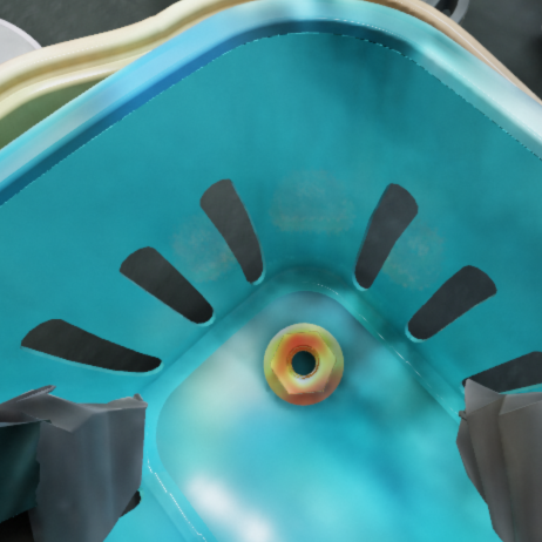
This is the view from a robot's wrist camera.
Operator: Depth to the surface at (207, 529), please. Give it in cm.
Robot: 20.2
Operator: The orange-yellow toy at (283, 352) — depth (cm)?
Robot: 20.2
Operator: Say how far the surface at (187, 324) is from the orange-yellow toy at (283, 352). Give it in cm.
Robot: 4.0
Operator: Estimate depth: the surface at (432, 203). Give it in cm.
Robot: 13.4
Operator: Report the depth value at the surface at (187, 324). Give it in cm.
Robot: 19.8
